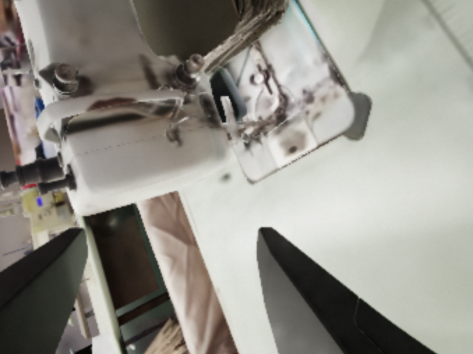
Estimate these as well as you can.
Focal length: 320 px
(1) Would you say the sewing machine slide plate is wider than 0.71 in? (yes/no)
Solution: yes
